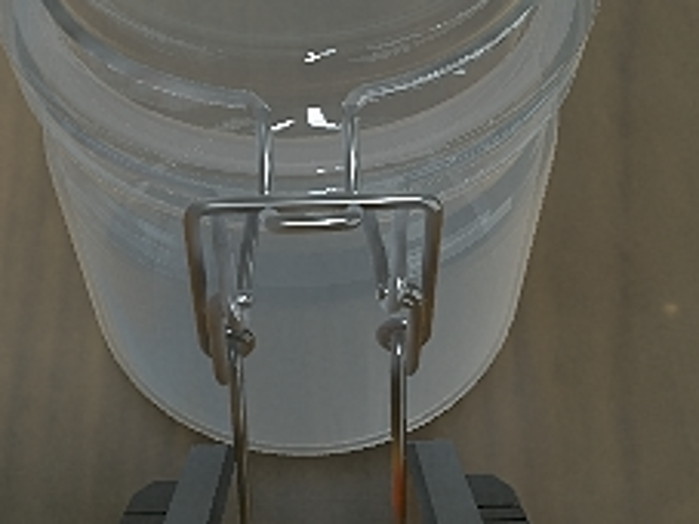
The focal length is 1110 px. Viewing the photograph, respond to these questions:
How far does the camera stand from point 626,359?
204 millimetres

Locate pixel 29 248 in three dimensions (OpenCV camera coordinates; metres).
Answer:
(-0.063, -0.003, 0.215)

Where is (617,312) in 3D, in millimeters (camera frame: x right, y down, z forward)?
(50, 9, 210)

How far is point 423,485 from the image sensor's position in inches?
5.35

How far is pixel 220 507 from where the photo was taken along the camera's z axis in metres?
0.13

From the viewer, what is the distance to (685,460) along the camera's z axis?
0.19 m

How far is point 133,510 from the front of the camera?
0.14 m

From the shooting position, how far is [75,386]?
199 mm

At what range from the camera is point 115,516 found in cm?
18.6

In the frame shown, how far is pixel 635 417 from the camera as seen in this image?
0.20 meters

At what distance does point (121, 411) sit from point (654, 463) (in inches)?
3.66

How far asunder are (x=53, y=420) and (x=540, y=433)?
85 millimetres

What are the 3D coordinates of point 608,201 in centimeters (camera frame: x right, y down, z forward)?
(5.1, -1.2, 22.4)

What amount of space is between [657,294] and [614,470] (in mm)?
38

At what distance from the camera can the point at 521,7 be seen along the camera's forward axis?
0.13 metres
